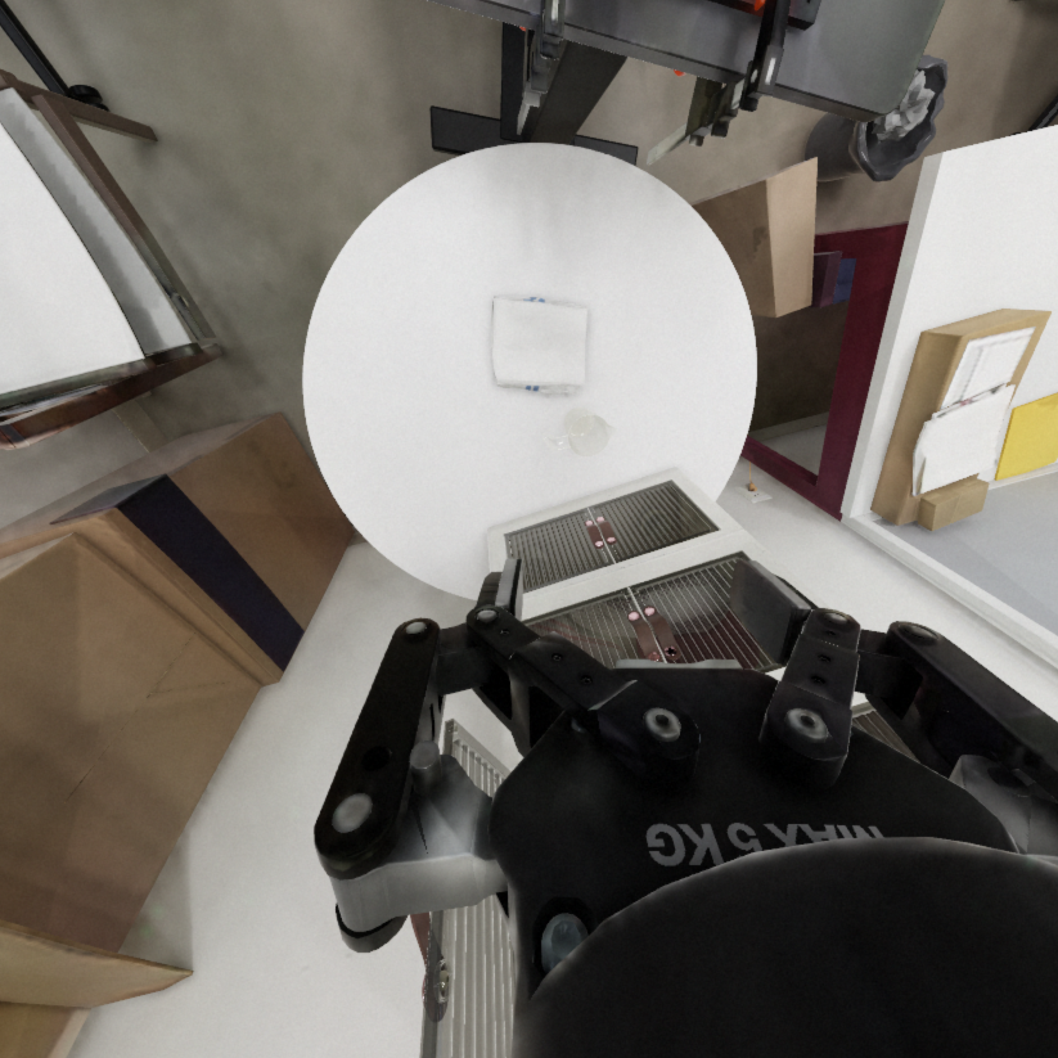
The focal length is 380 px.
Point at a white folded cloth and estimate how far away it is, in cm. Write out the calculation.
Position in the image: (539, 345)
Opposite edges: (491, 343), (584, 347)
Apparent span = sqrt((584 - 491)^2 + (347 - 343)^2) = 93 px
True span: about 16.8 cm
Depth = focal length * true span / apparent span = 380 * 16.8 / 93 = 68.6 cm
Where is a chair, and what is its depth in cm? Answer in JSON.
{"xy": [36, 314], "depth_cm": 68.8}
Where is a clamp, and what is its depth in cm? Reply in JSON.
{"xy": [710, 99], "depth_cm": 43.8}
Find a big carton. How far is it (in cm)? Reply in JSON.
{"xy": [183, 517], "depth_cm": 87.5}
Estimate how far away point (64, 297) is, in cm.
68.0
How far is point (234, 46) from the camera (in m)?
0.918
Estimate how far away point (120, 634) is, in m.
0.738
